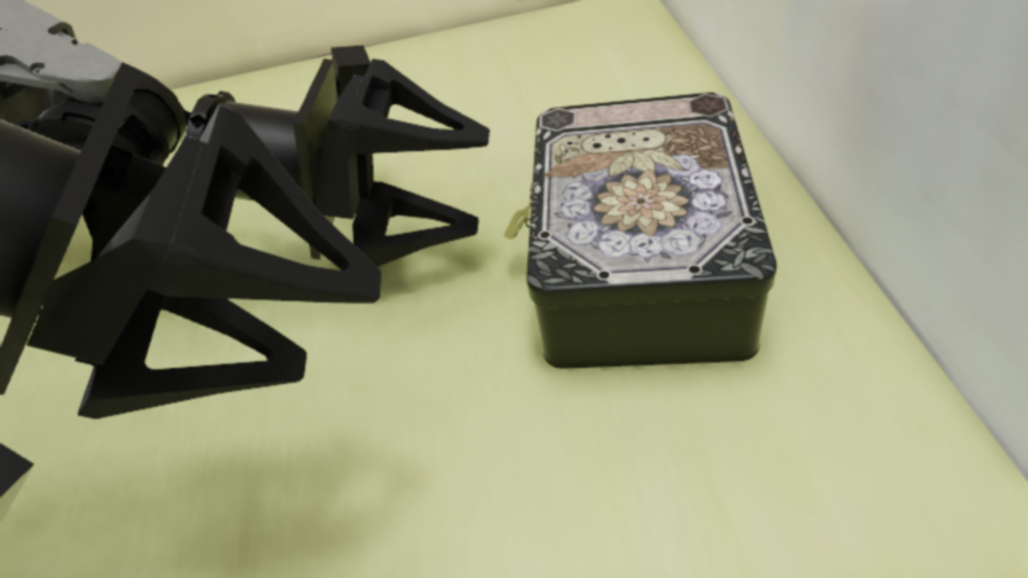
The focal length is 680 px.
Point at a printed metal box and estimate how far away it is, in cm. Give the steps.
Location: (640, 233)
Opposite edges: (528, 245), (765, 222)
Span in pixels = sqrt((765 - 528)^2 + (245 - 222)^2) = 238 px
True span: about 12.6 cm
Depth = focal length * true span / span in pixels = 680 * 12.6 / 238 = 36.0 cm
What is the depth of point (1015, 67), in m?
0.297
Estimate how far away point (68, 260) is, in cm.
53.9
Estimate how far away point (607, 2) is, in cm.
70.6
